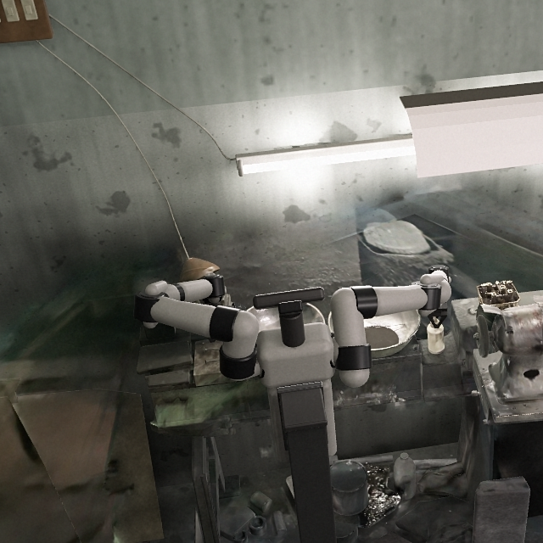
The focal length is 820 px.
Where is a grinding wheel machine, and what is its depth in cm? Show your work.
Pixel: (524, 382)
Edges: (521, 306), (530, 402)
Size in pixels = sqrt((530 - 521)**2 + (402 - 306)**2) = 96 px
Actual size ~ 30.3 cm
Distance from the camera = focal length * actual size / size in pixels = 820 * 30.3 / 96 = 258.8 cm
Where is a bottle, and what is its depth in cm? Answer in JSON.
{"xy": [405, 480], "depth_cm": 326.4}
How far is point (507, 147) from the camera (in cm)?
249.9
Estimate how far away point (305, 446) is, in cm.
207.5
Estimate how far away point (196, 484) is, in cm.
263.9
